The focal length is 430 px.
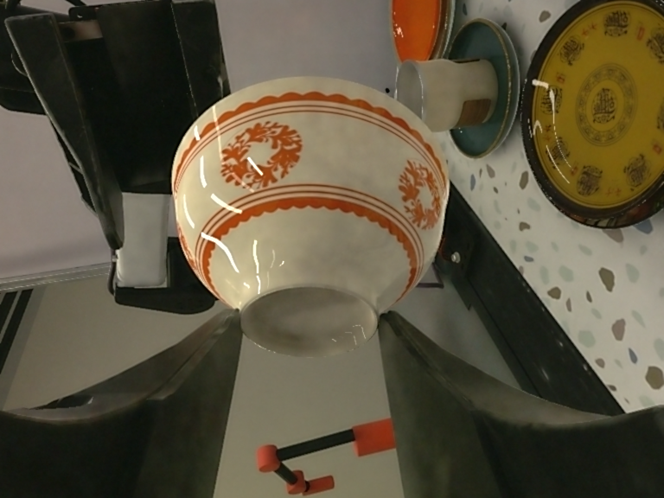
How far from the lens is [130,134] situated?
0.856 ft

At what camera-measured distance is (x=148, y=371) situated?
0.293 ft

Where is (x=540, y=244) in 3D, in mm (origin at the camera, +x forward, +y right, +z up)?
(418, 204, 5)

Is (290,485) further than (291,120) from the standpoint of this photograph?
Yes

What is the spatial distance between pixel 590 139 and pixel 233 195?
0.30 meters

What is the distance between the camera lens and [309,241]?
5.20 inches

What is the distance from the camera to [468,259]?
0.54 meters

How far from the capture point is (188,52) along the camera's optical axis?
232 millimetres

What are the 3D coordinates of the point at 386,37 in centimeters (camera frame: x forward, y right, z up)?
(71.4, 9.0, 35.3)

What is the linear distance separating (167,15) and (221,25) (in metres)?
0.47

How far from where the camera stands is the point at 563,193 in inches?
13.63

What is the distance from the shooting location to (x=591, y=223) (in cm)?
32.3

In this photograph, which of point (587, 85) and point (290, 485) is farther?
point (290, 485)

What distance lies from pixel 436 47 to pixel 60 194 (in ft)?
2.25

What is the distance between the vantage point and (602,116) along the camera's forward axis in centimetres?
30.7

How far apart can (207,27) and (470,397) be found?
233 millimetres

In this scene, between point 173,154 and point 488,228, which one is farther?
point 488,228
